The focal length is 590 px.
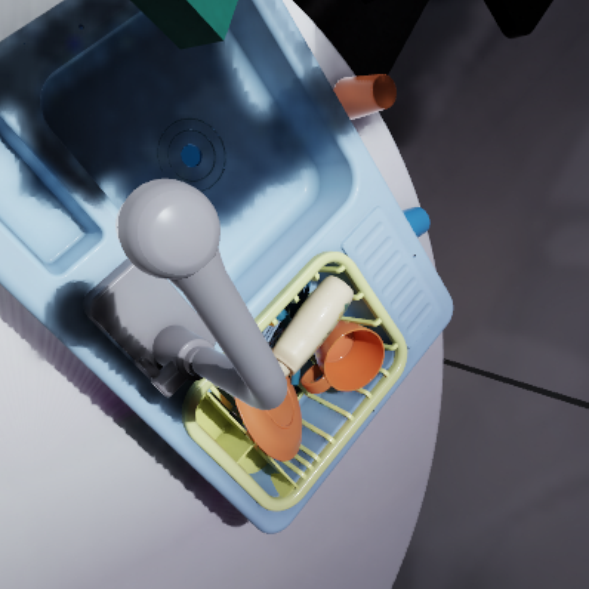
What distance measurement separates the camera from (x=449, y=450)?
1096 millimetres

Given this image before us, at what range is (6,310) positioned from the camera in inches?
17.17

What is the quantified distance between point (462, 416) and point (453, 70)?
106.6 cm

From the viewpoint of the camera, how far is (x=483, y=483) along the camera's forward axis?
1.02 meters

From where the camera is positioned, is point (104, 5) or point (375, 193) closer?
point (104, 5)

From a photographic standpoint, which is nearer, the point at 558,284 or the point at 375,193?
the point at 375,193

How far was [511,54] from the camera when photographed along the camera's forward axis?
1.53m

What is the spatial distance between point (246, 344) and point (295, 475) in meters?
0.28

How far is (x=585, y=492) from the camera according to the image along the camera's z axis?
89.1cm

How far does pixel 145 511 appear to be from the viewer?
1.706 feet

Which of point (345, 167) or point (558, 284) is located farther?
point (558, 284)

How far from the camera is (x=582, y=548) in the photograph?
858mm

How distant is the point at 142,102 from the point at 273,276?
158mm

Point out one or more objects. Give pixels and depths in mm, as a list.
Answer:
- blue toy sink (65,206): 385 mm
- yellow dish rack (213,418): 475 mm
- white container (332,299): 453 mm
- orange cup (360,354): 531 mm

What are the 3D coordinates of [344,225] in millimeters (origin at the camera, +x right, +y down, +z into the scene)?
(41, -56, 471)

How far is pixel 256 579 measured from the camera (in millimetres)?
597

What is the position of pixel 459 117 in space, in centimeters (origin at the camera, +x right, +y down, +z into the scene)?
(44.6, -47.8, 155.7)

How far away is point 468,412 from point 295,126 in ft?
2.59
